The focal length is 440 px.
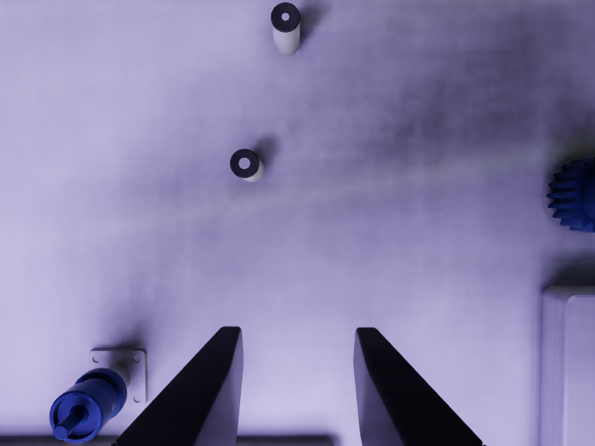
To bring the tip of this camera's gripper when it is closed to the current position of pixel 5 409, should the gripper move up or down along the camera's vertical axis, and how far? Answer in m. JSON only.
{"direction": "down", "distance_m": 0.032}

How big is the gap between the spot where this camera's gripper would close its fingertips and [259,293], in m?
0.04

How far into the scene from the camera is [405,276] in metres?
0.14

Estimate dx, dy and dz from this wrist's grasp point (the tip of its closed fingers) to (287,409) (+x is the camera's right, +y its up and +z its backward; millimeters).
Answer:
(-3, -32, -43)

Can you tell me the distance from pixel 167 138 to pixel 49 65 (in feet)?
0.14

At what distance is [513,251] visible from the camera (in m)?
0.14

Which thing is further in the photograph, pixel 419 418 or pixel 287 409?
pixel 287 409

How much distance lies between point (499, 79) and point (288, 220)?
7.7 cm

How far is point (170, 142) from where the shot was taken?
134 mm

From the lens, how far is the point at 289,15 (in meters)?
0.11

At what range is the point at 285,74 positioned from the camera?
0.13m

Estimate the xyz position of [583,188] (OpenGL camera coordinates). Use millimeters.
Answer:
(80, 10, -123)

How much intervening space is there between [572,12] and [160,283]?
0.15m

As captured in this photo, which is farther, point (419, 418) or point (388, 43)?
point (388, 43)

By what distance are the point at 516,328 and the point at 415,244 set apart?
1.62 inches

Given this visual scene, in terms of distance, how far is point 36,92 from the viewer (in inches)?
5.24

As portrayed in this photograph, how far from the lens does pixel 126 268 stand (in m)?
0.14

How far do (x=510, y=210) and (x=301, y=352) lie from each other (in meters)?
0.08

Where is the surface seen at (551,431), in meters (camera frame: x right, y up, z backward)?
(0.075, -0.062, -0.129)

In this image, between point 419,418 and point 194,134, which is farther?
point 194,134

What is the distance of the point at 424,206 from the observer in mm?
135

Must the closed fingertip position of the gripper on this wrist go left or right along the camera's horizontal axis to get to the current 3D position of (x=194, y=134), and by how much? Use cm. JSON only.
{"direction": "left", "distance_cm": 3.2}

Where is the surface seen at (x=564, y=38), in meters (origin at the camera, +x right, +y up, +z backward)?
(0.081, 0.056, -0.133)

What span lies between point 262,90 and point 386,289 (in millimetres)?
72

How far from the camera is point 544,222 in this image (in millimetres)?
135
